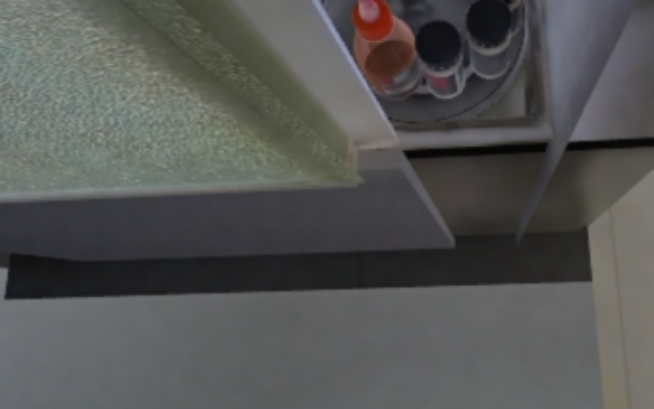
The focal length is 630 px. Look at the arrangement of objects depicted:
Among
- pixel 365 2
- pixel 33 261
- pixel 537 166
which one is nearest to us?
pixel 365 2

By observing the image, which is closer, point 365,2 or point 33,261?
point 365,2

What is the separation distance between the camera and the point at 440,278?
4.570ft

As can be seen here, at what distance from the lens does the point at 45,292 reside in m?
1.631

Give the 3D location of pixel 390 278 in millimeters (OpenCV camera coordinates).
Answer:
(143, 166, 1422)

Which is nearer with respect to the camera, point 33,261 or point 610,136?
point 610,136

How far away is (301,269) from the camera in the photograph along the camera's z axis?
4.852 ft

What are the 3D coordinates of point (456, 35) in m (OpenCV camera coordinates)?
(0.109, -0.144, 0.519)

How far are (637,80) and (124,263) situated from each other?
1298 millimetres

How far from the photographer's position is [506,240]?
53.84 inches

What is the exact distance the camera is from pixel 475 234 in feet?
4.509

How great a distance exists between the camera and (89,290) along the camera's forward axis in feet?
5.260

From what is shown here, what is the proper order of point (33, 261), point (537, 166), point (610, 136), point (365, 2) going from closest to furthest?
point (365, 2) → point (610, 136) → point (537, 166) → point (33, 261)

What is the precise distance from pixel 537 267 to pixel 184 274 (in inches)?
31.84

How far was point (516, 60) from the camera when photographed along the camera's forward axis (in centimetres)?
58.4

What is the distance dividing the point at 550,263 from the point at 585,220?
0.194 metres

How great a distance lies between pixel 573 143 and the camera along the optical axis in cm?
60.2

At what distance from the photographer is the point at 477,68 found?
59.2 centimetres

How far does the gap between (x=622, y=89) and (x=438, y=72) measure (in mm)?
201

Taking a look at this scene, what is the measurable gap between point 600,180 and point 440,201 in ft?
0.818

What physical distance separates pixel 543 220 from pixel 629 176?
1.356 ft

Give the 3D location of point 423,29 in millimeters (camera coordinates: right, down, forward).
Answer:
(82, -151, 527)
